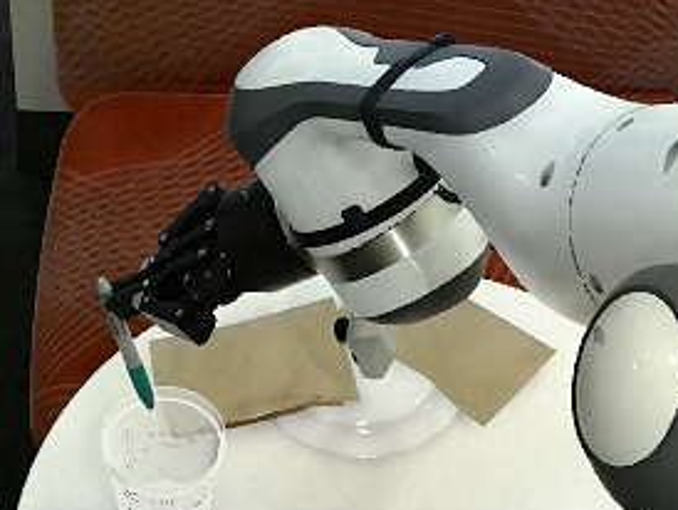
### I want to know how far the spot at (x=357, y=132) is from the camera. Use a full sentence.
The spot at (x=357, y=132) appears at a camera distance of 1.02 m.

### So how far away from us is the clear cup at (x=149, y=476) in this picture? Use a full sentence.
The distance between the lens and the clear cup at (x=149, y=476) is 1.55 m.

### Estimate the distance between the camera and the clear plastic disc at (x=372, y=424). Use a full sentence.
The clear plastic disc at (x=372, y=424) is at a depth of 1.60 m.

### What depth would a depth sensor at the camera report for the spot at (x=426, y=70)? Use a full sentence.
The camera sees the spot at (x=426, y=70) at a depth of 0.98 m.

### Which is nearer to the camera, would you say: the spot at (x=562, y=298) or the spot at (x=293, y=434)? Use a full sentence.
Comparing how far the spot at (x=562, y=298) and the spot at (x=293, y=434) are from the camera, the nearer is the spot at (x=562, y=298).

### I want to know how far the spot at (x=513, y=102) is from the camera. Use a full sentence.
The depth of the spot at (x=513, y=102) is 0.93 m.

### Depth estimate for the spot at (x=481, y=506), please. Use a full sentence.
The range from the camera to the spot at (x=481, y=506) is 1.57 m.

